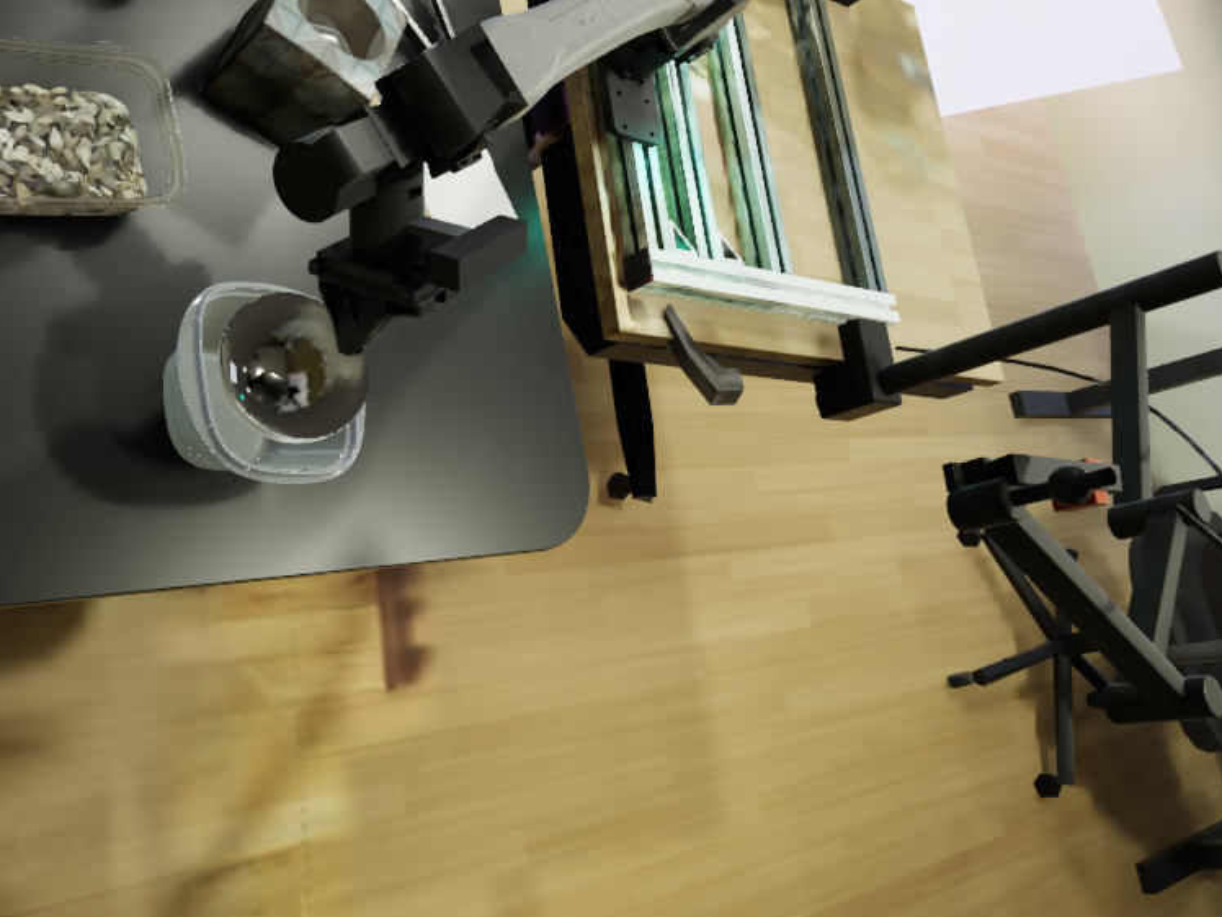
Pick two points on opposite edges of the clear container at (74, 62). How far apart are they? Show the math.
Actual span ≈ 13.3 cm
Edge pixels: (50, 42), (50, 215)
Span in pixels = 215 − 42 = 173 px
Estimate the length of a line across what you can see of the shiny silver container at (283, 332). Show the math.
Actual span ≈ 12.3 cm
Edge pixels: (237, 313), (342, 428)
Span in pixels = √((342 − 237)² + (428 − 313)²) = 156 px
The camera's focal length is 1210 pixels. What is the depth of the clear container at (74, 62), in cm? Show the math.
Depth = focal length × actual span ÷ span in pixels = 1210 × 13.3 ÷ 173 = 93.0 cm
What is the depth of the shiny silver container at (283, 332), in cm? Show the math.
Depth = focal length × actual span ÷ span in pixels = 1210 × 12.3 ÷ 156 = 95.4 cm
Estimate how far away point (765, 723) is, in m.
2.338
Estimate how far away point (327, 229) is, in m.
1.134
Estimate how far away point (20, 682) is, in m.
1.540
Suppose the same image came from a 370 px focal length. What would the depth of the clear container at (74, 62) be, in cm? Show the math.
Depth = focal length × actual span ÷ span in pixels = 370 × 13.3 ÷ 173 = 28.4 cm
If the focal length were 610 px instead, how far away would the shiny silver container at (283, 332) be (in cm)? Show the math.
Depth = focal length × actual span ÷ span in pixels = 610 × 12.3 ÷ 156 = 48.1 cm
